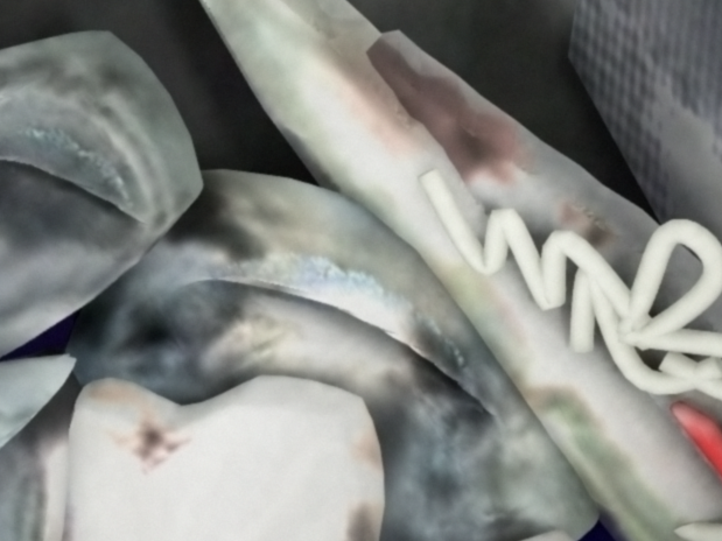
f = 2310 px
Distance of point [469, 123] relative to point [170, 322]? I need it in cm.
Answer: 8.2 cm
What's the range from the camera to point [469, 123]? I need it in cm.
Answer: 46.6 cm
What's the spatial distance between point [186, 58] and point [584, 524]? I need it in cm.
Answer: 14.7 cm
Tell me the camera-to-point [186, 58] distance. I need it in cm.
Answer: 52.3 cm
